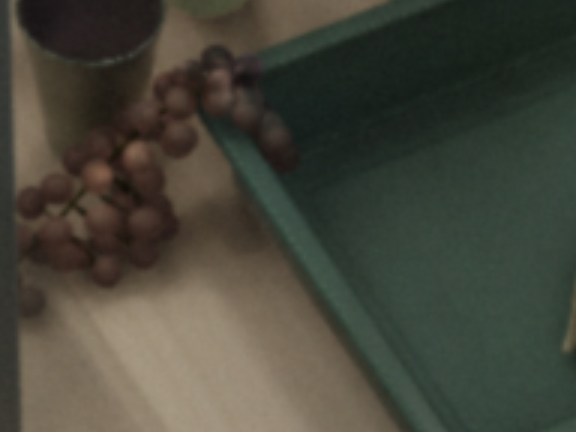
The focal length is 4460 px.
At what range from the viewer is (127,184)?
2.29m

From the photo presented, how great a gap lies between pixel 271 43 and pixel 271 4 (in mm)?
27

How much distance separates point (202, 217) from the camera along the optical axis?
89.92 inches

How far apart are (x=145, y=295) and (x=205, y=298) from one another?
3.0 centimetres

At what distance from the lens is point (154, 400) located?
2213mm

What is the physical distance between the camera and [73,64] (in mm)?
2209

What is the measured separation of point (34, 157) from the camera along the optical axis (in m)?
2.30

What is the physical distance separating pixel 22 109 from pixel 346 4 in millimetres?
186

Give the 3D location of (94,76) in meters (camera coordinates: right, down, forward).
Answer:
(-0.096, -0.069, 2.217)

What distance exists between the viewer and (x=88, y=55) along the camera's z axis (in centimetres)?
230.2

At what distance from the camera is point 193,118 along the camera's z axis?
7.623 ft

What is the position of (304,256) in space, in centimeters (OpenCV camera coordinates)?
(0.8, 2.0, 218.2)

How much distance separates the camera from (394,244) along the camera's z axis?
227.2cm

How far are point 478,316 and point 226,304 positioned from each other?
5.01 inches
